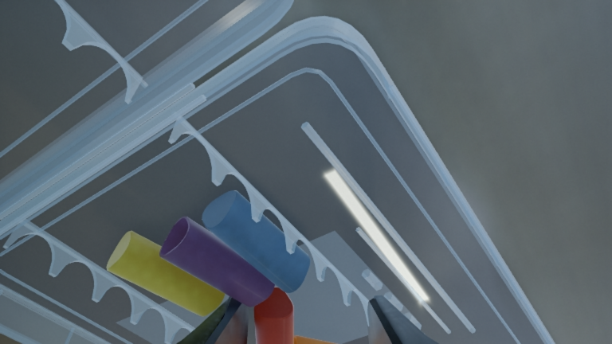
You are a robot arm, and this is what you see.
Between the surface at (429,19) and the blue cap at (272,252), the lens is nearest to the surface at (429,19).
The camera depth at the surface at (497,201) is 124 millimetres.
The distance from the camera to the surface at (610,115) is 106 millimetres.
Seen from the camera, the surface at (554,163) lies at a depth of 116 millimetres.
The range from the camera to the surface at (239,294) is 129 millimetres.
The surface at (481,221) appears at a camera distance of 129 millimetres.
